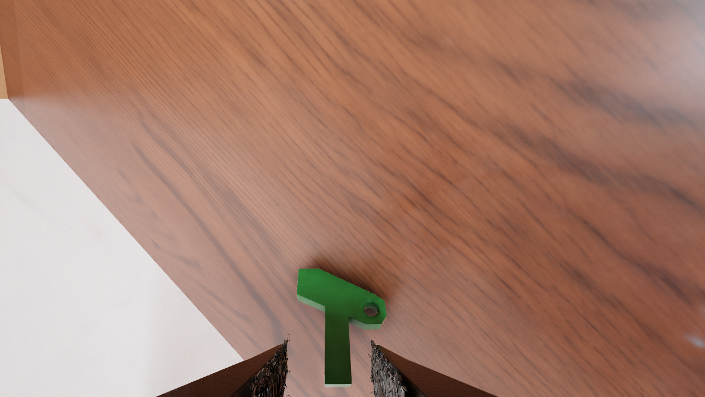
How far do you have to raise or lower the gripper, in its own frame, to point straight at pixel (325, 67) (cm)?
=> Up by 14.6 centimeters.
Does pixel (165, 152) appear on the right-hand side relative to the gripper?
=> No.
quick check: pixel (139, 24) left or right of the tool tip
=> Left.
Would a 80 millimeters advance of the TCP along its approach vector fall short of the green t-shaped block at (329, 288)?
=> No.
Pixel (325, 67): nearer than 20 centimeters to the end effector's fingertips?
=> Yes.
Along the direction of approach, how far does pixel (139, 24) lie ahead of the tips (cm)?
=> 5.0 centimeters.
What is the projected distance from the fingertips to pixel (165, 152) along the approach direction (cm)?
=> 8.2 centimeters.
